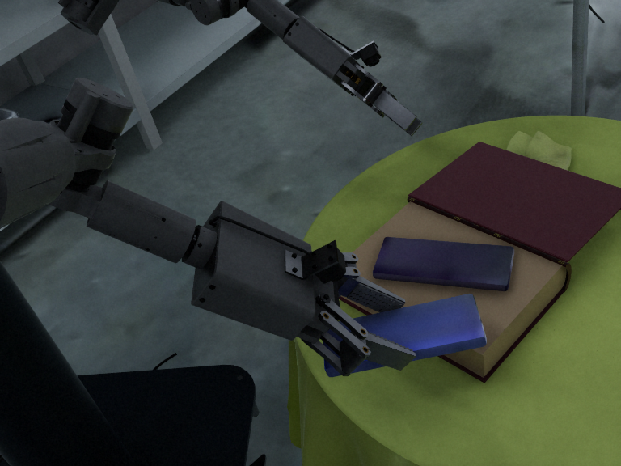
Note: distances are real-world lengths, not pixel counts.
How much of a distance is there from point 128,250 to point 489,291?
1.598 m

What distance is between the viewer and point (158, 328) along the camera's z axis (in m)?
1.897

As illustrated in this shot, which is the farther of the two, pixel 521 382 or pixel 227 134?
pixel 227 134

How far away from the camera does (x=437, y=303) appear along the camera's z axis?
0.677 meters

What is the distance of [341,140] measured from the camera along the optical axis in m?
2.395

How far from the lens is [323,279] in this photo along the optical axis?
603 millimetres

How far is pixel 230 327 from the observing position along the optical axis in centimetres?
184.7

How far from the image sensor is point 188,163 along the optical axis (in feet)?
8.123

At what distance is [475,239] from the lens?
2.713 feet

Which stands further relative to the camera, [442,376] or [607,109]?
[607,109]

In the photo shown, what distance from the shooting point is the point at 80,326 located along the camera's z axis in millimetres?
1962

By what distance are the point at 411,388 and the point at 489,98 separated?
1853mm

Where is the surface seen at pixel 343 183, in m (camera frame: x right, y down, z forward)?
(0.103, -0.156, 2.215)

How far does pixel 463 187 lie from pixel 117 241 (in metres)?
1.547

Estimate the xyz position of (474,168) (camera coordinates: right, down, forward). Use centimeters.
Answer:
(21.5, -8.4, 92.7)

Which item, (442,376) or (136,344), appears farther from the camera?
(136,344)

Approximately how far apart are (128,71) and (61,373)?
5.166 ft
